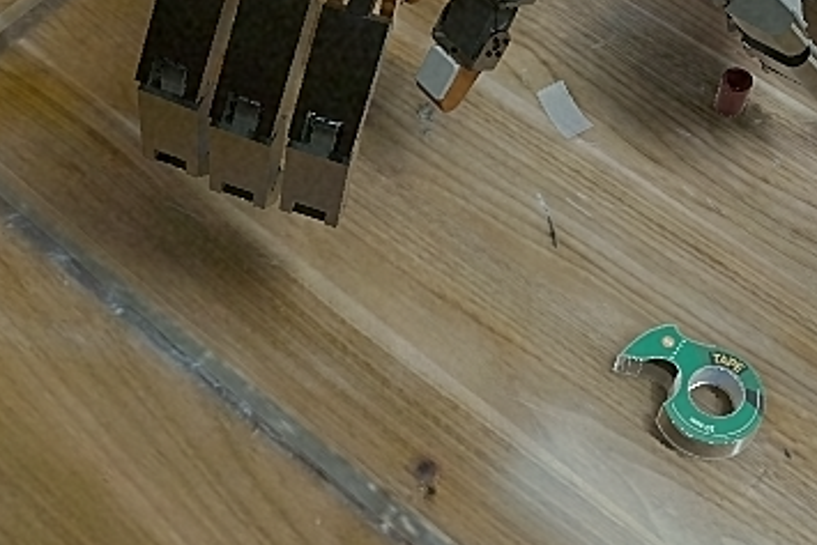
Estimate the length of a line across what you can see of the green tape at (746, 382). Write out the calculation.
Actual span ≈ 7.9 cm
Opposite edges: (642, 335), (749, 443)
Apparent span = sqrt((749 - 642)^2 + (443 - 335)^2) = 152 px
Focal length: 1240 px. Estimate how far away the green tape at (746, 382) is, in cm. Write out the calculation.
Depth = focal length * actual span / apparent span = 1240 * 7.9 / 152 = 64.4 cm
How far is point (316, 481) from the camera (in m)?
0.680
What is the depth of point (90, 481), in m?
0.692
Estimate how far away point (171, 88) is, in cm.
58.3
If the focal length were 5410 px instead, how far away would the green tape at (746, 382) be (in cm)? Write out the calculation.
Depth = focal length * actual span / apparent span = 5410 * 7.9 / 152 = 281.2 cm
